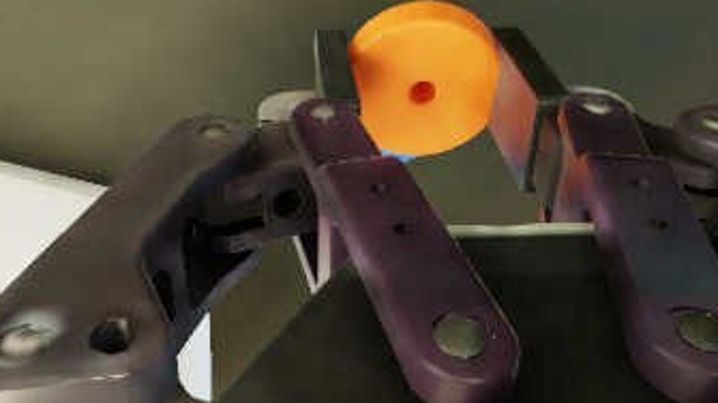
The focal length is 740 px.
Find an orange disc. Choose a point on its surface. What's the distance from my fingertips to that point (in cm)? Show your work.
Where the fingertips would meet: pixel (416, 64), depth ≈ 17.4 cm
Orange disc: pixel (416, 103), depth ≈ 16.6 cm
Forward = object depth - fingertip depth = 16.6 - 17.4 = -0.8 cm
Right of the fingertips ≈ -0.1 cm
Down from the fingertips ≈ 0.9 cm
Total distance = sqrt(forward^2 + right^2 + down^2) = sqrt((-0.8)^2 + (-0.1)^2 + 0.9^2) = 1.2 cm
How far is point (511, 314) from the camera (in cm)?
8.9
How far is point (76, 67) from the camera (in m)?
0.21
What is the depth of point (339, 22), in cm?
20.5
